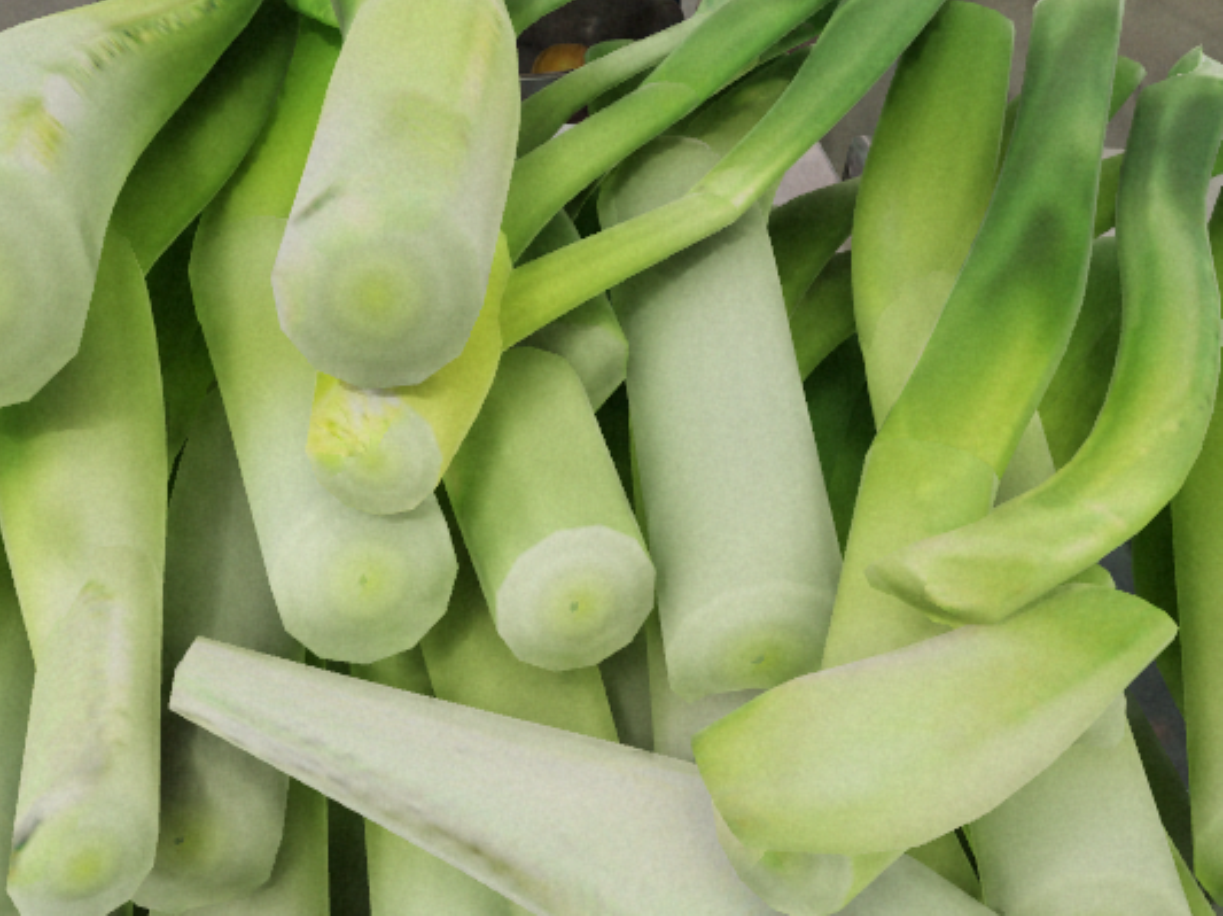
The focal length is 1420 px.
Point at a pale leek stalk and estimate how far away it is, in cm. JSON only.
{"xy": [597, 804], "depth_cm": 16.5}
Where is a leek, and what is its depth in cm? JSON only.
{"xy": [971, 696], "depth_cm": 14.6}
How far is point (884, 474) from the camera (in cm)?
18.8
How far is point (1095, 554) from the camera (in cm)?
17.4
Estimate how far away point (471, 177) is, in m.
0.16
